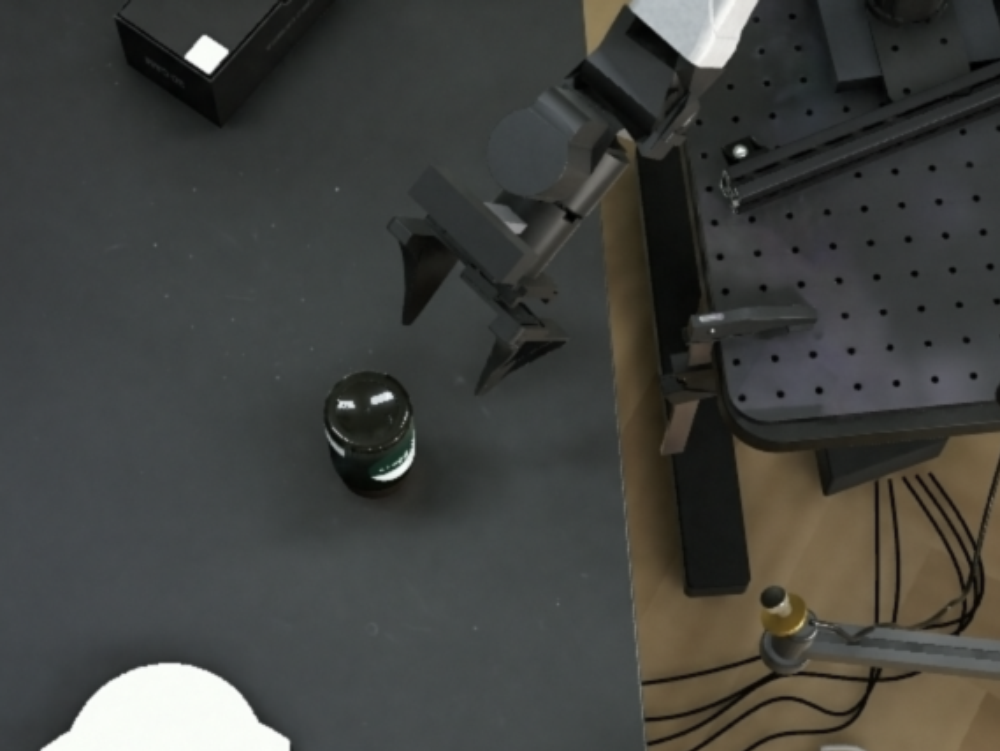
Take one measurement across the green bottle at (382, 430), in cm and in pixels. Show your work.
Physical span ~ 6.5 cm
Edge pixels: (325, 430), (414, 430)
Apparent span = 414 - 325 = 89 px
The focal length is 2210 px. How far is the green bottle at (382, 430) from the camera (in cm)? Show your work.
Depth = focal length * physical span / apparent span = 2210 * 6.5 / 89 = 161.4 cm
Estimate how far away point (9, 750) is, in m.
1.604
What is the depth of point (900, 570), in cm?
241.4
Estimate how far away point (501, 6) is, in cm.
182.8
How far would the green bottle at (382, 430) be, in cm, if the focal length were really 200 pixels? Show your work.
Depth = focal length * physical span / apparent span = 200 * 6.5 / 89 = 14.6 cm
